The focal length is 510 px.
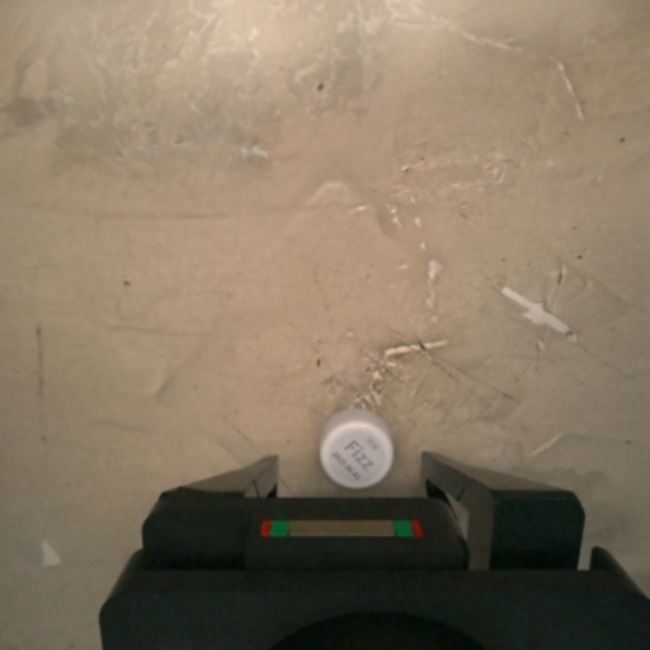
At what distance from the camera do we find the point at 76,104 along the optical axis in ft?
0.624

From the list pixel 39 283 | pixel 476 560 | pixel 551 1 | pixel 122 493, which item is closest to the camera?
pixel 476 560

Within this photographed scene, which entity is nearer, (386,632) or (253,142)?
(386,632)

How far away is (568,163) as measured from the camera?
0.628 ft

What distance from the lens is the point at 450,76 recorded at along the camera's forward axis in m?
0.185

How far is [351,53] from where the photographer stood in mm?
184

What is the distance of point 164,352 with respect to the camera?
211 millimetres

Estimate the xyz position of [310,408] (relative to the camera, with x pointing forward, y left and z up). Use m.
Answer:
(0.215, 0.006, -0.035)

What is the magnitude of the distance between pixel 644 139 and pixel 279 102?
137 mm

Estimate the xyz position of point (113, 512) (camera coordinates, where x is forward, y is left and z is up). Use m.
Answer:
(0.229, 0.095, -0.085)

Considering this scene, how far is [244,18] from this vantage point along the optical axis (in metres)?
0.183

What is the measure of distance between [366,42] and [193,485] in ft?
0.528

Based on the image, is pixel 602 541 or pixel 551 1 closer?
pixel 551 1

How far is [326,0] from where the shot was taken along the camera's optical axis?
181mm

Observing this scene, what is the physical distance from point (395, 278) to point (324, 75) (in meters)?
0.080

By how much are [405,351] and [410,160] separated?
0.246 ft

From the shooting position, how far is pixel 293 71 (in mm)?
186
